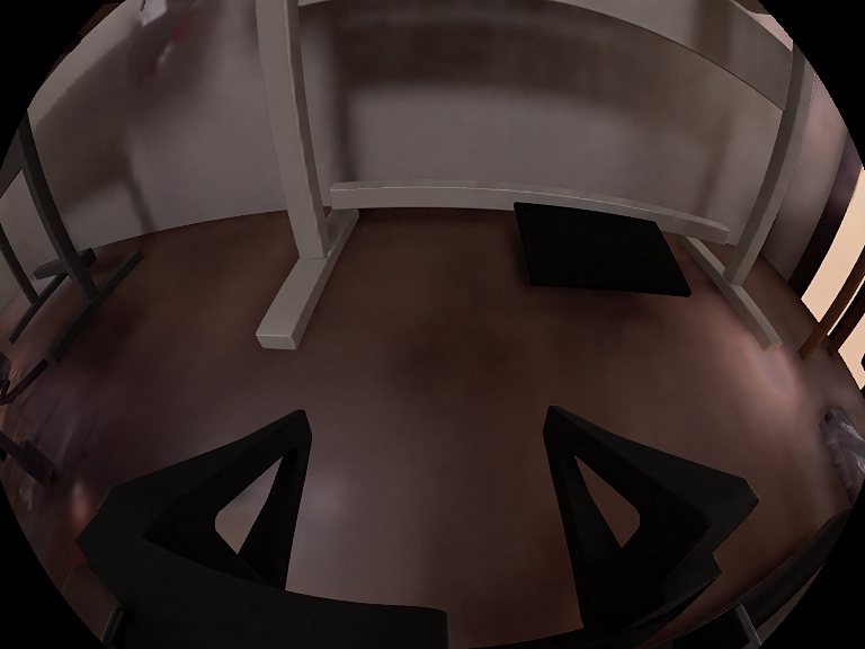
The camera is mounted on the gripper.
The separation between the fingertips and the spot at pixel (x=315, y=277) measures 0.423 meters.
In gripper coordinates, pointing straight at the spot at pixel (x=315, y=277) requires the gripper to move down.
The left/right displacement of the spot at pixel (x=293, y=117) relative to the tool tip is 0.185 meters to the left.
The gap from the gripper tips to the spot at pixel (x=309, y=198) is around 0.438 meters.
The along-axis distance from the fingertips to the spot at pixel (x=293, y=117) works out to 0.344 meters.
